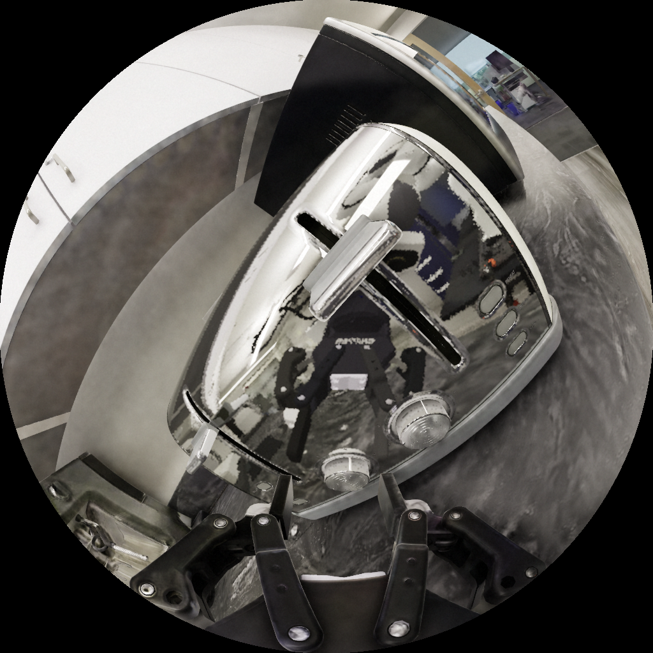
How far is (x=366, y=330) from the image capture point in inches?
3.46

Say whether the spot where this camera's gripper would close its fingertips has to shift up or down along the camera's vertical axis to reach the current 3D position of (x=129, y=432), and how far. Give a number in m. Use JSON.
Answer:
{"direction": "down", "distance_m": 0.158}

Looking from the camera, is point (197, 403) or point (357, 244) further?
point (197, 403)

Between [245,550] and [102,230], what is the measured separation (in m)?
0.43

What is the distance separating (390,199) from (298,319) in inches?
2.31

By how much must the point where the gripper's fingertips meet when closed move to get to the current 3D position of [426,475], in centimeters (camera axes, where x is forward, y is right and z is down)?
(0.7, 6.5, 0.7)

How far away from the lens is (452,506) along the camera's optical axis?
91 mm

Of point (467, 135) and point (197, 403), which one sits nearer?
point (197, 403)

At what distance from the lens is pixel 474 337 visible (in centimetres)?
8.5

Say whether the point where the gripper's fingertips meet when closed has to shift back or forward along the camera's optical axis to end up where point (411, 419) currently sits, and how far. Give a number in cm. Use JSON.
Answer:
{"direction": "back", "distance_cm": 2.4}

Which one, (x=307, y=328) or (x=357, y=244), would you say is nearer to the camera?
(x=357, y=244)

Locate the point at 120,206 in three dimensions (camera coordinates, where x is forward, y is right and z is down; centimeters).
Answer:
(21.6, -32.9, -19.1)

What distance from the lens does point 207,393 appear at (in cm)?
11.1

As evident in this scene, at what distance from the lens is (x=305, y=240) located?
83 mm

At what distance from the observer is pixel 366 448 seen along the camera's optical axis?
0.11 m

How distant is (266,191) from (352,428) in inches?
19.81

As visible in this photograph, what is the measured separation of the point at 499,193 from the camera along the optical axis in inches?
8.50

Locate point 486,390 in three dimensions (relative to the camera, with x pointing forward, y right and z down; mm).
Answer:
(96, 85, 34)

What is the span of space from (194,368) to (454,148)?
0.35 meters

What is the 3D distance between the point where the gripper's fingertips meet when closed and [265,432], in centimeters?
5.6

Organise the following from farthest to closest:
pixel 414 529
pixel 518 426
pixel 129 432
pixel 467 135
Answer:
pixel 129 432 > pixel 467 135 > pixel 518 426 > pixel 414 529

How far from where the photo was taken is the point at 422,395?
9.6 centimetres

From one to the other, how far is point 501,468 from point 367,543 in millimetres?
110

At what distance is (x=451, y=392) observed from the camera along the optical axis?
96mm

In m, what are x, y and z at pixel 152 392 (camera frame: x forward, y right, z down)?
(0.403, -0.407, 0.155)

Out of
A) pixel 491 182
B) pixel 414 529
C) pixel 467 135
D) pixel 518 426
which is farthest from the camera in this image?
pixel 491 182

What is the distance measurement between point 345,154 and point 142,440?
25.25 inches
